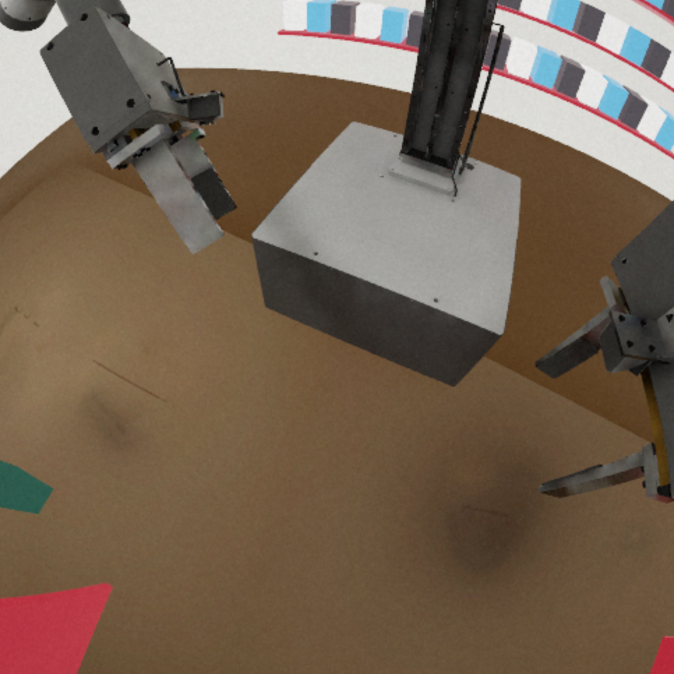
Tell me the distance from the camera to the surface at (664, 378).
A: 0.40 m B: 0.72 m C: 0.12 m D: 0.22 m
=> C
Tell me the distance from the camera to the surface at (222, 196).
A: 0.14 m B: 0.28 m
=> B
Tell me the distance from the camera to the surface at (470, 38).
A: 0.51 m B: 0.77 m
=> A
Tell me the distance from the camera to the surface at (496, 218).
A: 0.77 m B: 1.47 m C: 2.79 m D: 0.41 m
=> A
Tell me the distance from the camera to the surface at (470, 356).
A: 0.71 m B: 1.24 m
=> A
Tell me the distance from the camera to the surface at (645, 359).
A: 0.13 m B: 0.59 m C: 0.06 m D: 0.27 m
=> A
